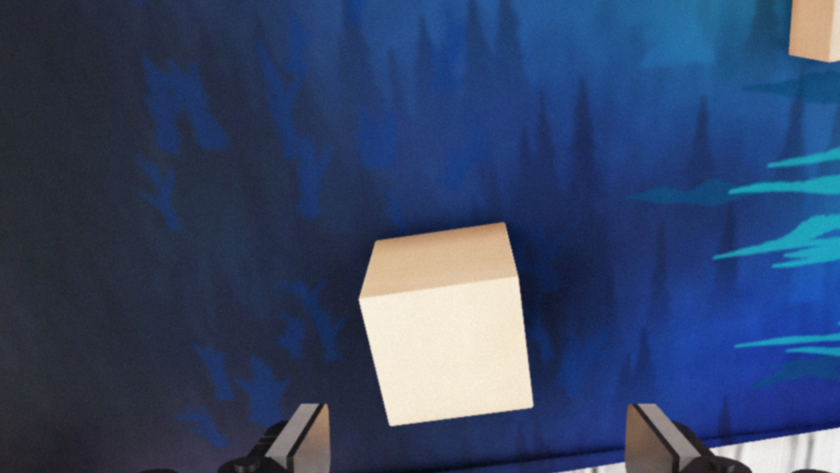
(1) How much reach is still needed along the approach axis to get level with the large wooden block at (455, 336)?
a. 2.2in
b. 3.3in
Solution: a.
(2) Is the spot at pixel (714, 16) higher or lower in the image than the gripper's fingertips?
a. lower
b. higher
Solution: b.
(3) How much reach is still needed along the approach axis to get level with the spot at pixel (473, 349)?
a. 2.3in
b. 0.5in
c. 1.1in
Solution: a.
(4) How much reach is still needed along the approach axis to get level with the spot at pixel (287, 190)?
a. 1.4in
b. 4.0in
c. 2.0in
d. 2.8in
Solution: b.
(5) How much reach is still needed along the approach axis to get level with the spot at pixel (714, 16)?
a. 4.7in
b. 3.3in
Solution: b.
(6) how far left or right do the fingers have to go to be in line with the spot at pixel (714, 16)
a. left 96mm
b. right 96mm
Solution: b.
